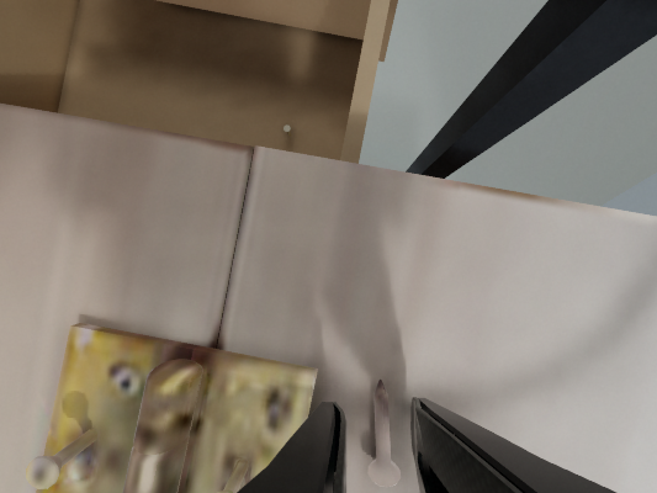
### Find the depth of point (x=377, y=277).
2.8 inches

### From where this photo was taken, how far away is point (x=10, y=443)?
3.1 inches

### Find the distance between point (x=79, y=123) and the camera.
3.1 inches

### Please tell me the depth of point (x=100, y=401) as seen from the camera.
2.9 inches

### Where along the depth axis is point (x=342, y=286), counting from the camera?
2.8 inches

